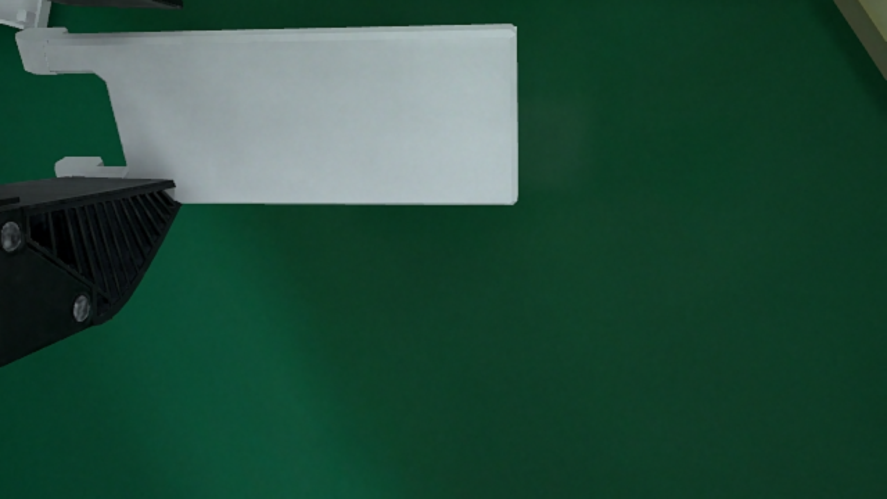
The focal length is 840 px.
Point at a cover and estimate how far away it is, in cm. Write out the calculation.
Location: (316, 132)
Edges: (115, 117), (516, 114)
Apparent span = √((516 - 115)² + (117 - 114)²) = 401 px
True span ≈ 8.5 cm
Distance = focal length · true span / apparent span = 840 · 8.5 / 401 = 17.8 cm
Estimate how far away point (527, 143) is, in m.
0.243
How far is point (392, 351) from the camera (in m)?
0.260
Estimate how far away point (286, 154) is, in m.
0.179
